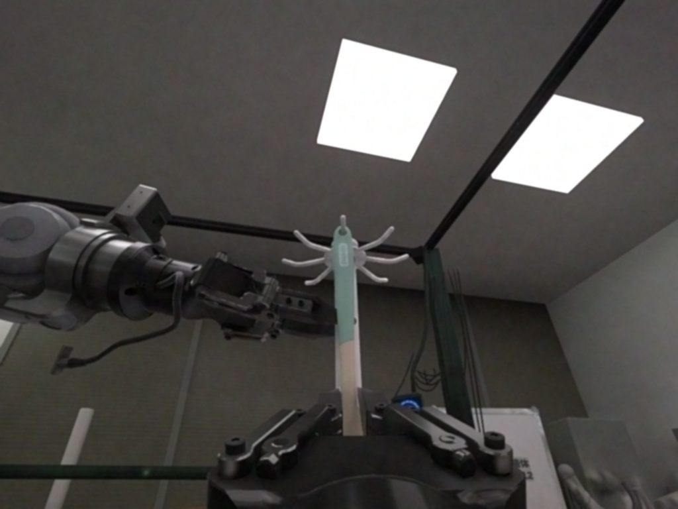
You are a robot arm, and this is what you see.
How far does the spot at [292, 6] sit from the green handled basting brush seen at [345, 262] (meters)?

1.795

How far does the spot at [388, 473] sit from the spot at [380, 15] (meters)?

1.979

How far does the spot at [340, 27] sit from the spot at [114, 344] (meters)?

1.853

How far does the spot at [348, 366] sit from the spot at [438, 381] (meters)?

1.453

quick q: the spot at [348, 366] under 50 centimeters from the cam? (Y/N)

Y

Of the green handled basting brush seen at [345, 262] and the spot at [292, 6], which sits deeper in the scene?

spot at [292, 6]

